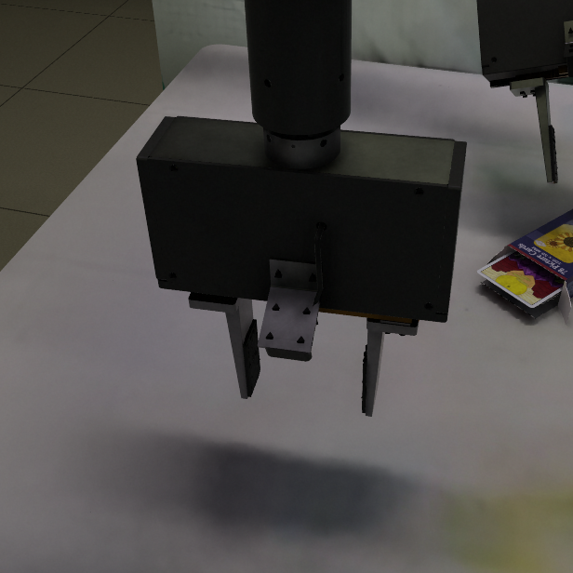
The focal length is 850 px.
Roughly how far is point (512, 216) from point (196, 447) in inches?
14.80

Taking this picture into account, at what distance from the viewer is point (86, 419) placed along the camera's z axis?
0.59 meters

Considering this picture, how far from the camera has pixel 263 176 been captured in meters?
0.40

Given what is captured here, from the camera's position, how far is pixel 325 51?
36.0 cm

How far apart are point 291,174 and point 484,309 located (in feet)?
1.07

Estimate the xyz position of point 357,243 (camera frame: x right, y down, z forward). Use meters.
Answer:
(0.035, -0.021, 0.415)

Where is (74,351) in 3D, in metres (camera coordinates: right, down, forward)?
(-0.159, 0.048, 0.647)

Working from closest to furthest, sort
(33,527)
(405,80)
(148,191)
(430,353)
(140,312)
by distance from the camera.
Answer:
1. (148,191)
2. (33,527)
3. (430,353)
4. (140,312)
5. (405,80)

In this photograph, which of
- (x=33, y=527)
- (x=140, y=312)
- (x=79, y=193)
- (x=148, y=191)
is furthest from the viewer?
(x=79, y=193)

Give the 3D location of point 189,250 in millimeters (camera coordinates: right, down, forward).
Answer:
(-50, -19, 443)

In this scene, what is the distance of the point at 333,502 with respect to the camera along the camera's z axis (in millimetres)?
537

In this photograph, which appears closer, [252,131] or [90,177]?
[252,131]

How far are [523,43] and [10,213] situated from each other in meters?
1.69

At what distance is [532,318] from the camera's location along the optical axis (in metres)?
0.67

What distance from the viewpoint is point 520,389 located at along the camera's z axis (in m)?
0.61

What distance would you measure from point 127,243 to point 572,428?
1.312 feet

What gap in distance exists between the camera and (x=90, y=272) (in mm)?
721

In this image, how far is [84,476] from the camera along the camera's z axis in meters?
0.56

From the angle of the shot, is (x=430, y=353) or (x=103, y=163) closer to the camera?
(x=430, y=353)

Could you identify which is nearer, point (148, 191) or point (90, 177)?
point (148, 191)

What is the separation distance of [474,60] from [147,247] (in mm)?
484

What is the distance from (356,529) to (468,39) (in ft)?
2.15

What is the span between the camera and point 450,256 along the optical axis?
0.41m
